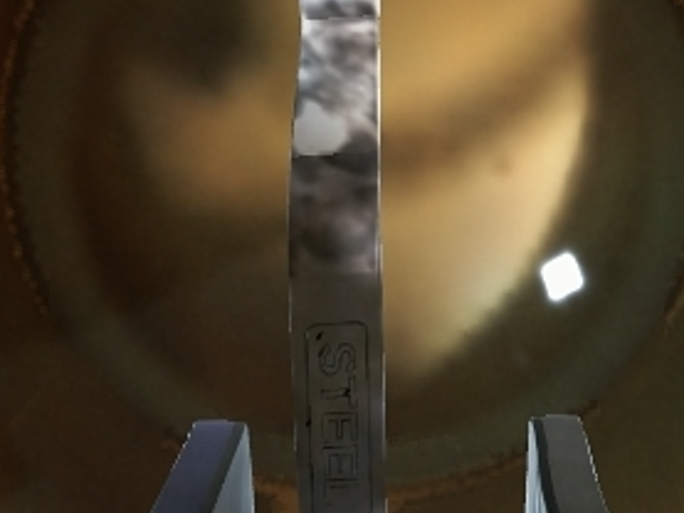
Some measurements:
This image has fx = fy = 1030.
* **real distance point (334, 35) to point (354, 309) (meters):** 0.04
* **point (307, 45) → point (359, 479) length (meters):** 0.06
* **point (324, 262) depth estimate (meters):** 0.13
* **point (366, 67) depth (from camera) (meters):** 0.15
* **point (334, 35) depth value (meters):** 0.15
* **camera range to point (307, 45) (meters):** 0.15
* **line length point (304, 339) to point (324, 262) (meters):** 0.01
